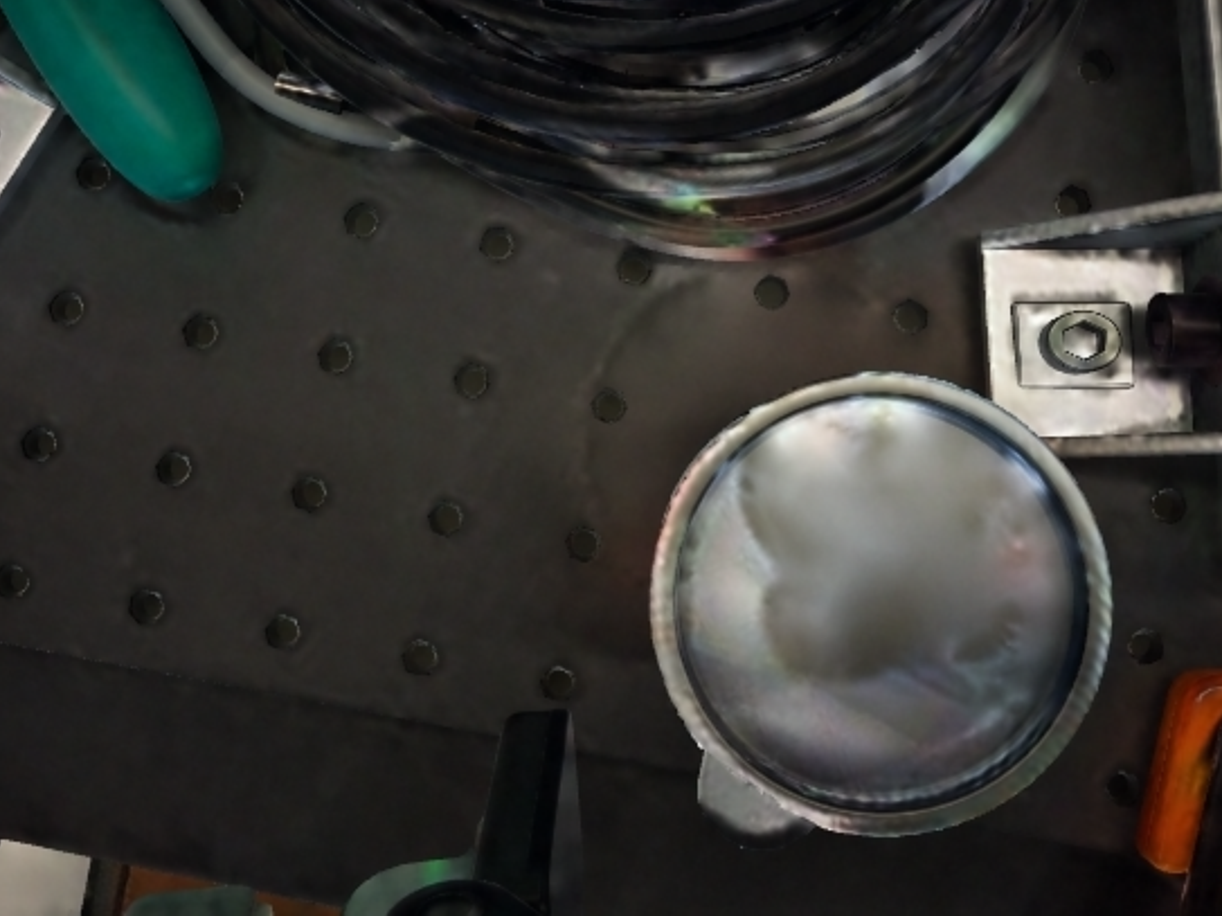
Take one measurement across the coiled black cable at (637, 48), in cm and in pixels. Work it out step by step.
True span ≈ 14.2 cm
Opposite edges: (254, 48), (1068, 48)
Apparent span = 1068 − 254 = 814 px
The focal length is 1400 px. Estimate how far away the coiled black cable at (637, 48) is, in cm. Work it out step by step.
Depth = focal length × true span / apparent span = 1400 × 14.2 / 814 = 24.4 cm
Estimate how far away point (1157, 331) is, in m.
0.232
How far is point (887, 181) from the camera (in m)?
0.236
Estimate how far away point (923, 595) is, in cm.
20.1
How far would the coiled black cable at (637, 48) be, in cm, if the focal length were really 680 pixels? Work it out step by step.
Depth = focal length × true span / apparent span = 680 × 14.2 / 814 = 11.9 cm
